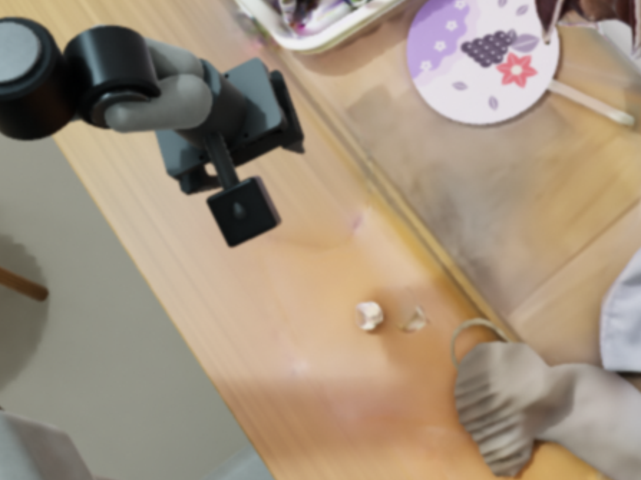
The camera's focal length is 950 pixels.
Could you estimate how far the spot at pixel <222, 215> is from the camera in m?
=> 0.72
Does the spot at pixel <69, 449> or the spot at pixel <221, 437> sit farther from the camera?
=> spot at pixel <221, 437>
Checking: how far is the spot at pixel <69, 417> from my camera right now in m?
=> 1.89
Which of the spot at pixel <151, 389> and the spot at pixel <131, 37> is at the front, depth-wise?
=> spot at pixel <131, 37>
